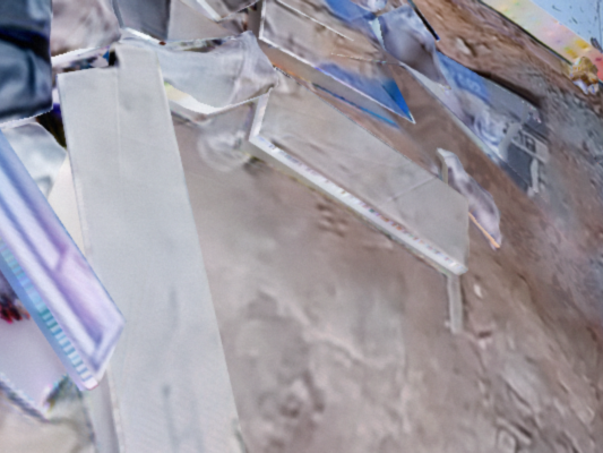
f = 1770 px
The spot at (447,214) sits 247 centimetres from the camera.
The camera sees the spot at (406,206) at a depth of 241 centimetres.
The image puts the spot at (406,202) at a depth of 241 centimetres.
